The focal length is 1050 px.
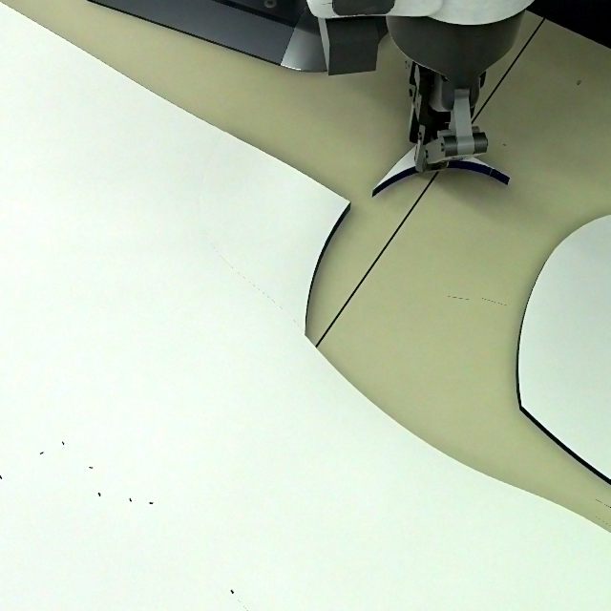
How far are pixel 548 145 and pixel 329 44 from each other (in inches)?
9.98

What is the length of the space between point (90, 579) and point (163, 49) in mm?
382

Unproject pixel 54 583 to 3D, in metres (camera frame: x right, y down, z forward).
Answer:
(-0.139, 0.154, 0.579)

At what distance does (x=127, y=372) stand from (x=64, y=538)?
0.345 ft

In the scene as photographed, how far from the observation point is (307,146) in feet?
2.365

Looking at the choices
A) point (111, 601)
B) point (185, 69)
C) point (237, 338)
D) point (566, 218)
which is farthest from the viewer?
point (185, 69)

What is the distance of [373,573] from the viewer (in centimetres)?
58.2

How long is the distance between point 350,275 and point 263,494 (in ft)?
0.516

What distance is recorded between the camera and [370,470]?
60.9 cm

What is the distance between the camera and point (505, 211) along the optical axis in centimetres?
69.8

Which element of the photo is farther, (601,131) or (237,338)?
(601,131)

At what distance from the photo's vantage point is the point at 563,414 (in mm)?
627

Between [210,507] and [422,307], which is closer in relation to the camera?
[210,507]

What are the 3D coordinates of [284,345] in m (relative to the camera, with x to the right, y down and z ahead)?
(-0.013, 0.024, 0.644)

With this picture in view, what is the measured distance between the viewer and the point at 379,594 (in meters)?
0.577

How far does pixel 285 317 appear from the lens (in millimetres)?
652

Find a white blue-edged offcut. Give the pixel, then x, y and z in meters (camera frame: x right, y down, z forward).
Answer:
(409, 169), at (0.069, -0.090, 0.694)

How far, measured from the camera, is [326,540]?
0.590 metres
